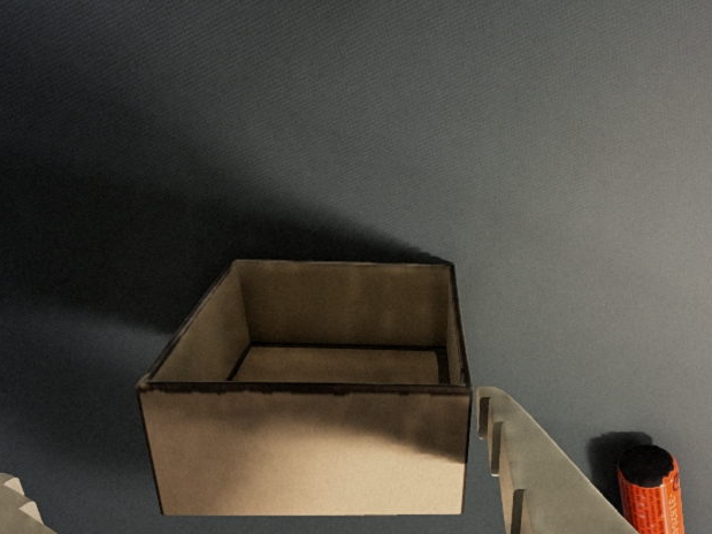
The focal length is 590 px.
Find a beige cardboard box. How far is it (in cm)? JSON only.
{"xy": [231, 402], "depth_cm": 11.4}
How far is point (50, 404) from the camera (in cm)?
19.1
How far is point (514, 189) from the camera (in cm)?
16.5
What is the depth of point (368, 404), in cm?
11.5
